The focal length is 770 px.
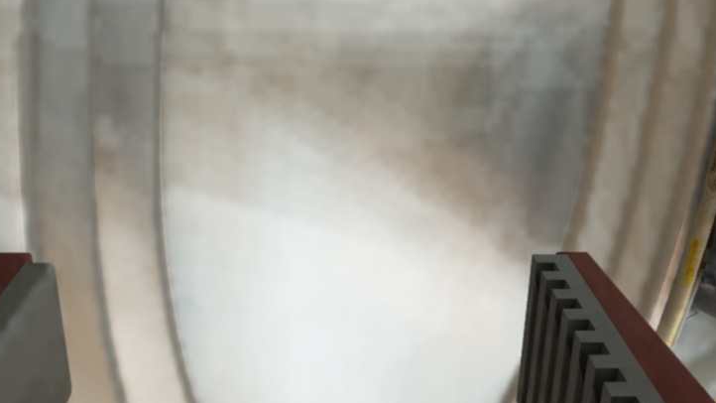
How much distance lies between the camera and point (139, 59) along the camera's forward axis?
0.167 m

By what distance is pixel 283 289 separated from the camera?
0.224 m

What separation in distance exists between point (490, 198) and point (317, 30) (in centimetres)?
10.5

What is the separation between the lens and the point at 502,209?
0.287 meters

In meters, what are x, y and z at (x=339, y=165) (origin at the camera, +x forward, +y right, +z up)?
(0.225, -0.005, 0.011)

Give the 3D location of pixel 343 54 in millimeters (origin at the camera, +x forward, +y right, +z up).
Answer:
(213, -4, 41)

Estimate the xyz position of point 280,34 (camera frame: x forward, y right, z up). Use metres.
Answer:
(0.197, -0.020, 0.043)

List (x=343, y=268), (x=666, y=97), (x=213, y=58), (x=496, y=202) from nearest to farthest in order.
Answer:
(x=213, y=58) < (x=343, y=268) < (x=496, y=202) < (x=666, y=97)

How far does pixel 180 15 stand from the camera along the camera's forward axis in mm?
176

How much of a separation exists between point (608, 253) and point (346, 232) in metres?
0.147

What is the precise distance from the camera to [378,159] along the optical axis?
0.235m

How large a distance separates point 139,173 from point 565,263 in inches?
4.56

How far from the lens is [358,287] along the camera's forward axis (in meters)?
0.246

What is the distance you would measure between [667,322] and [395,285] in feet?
0.540

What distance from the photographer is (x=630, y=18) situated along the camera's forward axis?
29.8cm

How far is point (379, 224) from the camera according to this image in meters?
0.244

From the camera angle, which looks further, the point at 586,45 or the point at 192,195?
the point at 586,45

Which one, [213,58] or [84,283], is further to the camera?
[213,58]

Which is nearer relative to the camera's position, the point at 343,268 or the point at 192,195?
the point at 192,195

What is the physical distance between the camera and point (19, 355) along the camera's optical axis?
0.077 meters

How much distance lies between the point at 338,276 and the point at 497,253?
3.17 inches

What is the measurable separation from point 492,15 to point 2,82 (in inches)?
6.54

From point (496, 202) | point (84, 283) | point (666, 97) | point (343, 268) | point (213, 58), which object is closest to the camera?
point (84, 283)
